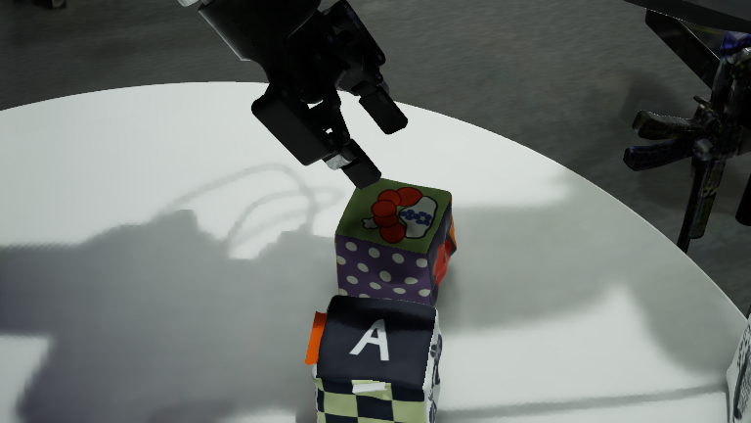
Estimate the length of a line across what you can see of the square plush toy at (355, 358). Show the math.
Real size: about 9.6 cm
Edge pixels: (306, 358), (439, 358)
Size in pixels = 439 - 306 = 133 px
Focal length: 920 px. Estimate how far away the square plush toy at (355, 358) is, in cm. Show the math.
Depth = focal length * real size / size in pixels = 920 * 9.6 / 133 = 66.4 cm
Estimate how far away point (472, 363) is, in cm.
70.5
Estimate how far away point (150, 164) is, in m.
0.897
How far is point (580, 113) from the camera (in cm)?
222.3
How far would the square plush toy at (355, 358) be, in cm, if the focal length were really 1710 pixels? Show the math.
Depth = focal length * real size / size in pixels = 1710 * 9.6 / 133 = 123.4 cm
